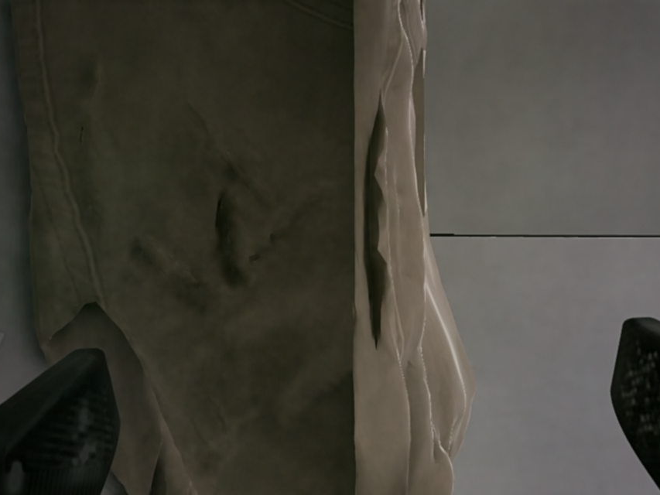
The z-distance from the camera to point <283, 118> is 21 cm.
From the camera's viewpoint, the farther of point <399, 435> and point <99, 225> is point <99, 225>.
Point <99, 225> lies at a distance from point <283, 118> of about 7 cm.
Between point <491, 221> and point <373, 428>, the lens is nearest to point <373, 428>.
The direct distance between point <491, 221> and point <74, 144> works out to 33 cm.
When point <109, 339> and point <74, 144> are compared by distance to the camera, the closer is point <74, 144>.
The Euclidean distance from point <109, 339> to point <399, 435> measures 16 cm.
